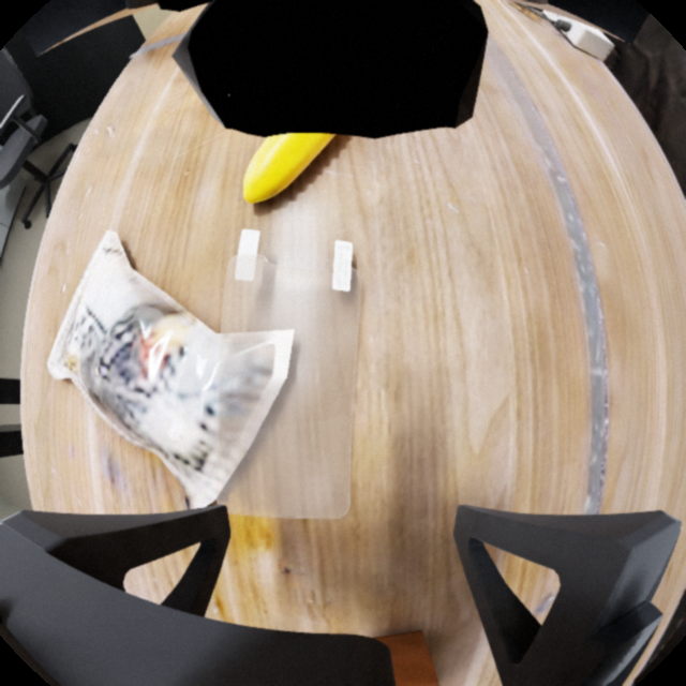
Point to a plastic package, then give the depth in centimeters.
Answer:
(149,382), 14.4 centimeters

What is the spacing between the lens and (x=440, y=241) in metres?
0.176

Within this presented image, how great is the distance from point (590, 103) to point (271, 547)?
0.526 metres

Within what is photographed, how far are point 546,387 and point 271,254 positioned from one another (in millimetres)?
187

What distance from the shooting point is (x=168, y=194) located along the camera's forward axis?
185mm

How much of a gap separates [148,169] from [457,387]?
27.7cm

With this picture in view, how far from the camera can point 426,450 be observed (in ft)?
0.524

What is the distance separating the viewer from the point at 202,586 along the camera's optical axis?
68 millimetres

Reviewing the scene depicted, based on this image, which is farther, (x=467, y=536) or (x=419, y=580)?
(x=419, y=580)

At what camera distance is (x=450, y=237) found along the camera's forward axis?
17.6 cm

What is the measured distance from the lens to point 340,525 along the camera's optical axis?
154mm

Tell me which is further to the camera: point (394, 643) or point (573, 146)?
point (573, 146)

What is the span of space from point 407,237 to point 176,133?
21.3 cm

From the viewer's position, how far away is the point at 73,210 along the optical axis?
0.188 metres

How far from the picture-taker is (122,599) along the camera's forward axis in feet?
0.074

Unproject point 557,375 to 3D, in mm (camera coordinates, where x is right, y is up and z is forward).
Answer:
(136, -21, 164)

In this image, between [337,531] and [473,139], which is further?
[473,139]

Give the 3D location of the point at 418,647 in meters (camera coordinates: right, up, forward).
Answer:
(0.047, -0.188, 0.122)
